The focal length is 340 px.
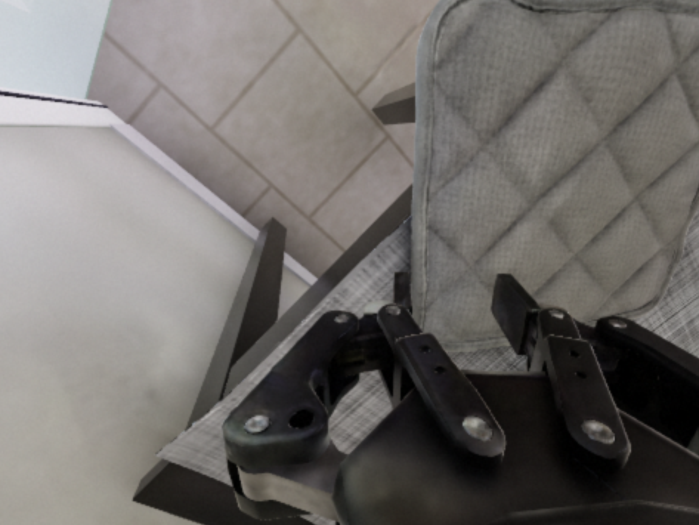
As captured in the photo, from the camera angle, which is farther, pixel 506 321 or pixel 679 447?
pixel 506 321

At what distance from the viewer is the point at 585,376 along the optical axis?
0.079 m

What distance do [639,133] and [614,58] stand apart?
0.160 ft

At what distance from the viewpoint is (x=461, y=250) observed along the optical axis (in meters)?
0.205

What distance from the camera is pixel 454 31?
0.164 m

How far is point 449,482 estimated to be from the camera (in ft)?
0.205

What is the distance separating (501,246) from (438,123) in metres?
0.086

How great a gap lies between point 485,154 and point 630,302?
17.3 cm

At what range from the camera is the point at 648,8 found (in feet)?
0.554

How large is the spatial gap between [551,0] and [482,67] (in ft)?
0.147

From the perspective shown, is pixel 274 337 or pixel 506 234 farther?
pixel 274 337

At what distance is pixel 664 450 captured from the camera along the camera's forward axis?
6.6cm

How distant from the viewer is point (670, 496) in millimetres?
57

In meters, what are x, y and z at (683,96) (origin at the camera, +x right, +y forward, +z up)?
(0.202, 0.188, 0.099)

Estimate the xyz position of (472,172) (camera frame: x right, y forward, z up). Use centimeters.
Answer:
(7.1, 18.8, 5.1)

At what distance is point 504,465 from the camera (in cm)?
6.5

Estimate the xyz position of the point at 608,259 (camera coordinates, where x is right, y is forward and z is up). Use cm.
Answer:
(18.3, 22.0, 0.2)

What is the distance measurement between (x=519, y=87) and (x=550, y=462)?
181mm

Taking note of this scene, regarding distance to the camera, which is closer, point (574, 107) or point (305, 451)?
point (305, 451)

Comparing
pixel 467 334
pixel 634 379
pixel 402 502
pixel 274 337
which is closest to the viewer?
pixel 402 502

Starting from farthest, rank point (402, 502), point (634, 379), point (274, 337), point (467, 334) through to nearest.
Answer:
point (274, 337) > point (467, 334) > point (634, 379) > point (402, 502)

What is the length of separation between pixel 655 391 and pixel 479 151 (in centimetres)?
14.0

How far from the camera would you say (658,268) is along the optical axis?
0.757 ft
